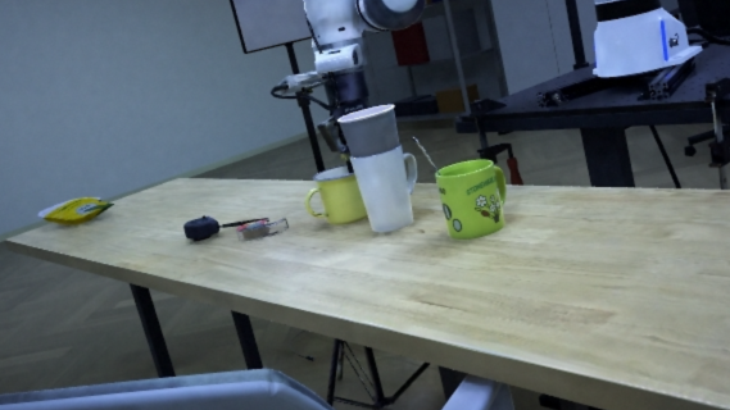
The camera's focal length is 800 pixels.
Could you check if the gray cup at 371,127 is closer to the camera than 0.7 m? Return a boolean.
False
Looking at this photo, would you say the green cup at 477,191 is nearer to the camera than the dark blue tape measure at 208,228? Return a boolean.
True
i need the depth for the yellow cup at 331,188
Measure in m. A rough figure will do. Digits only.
1.4
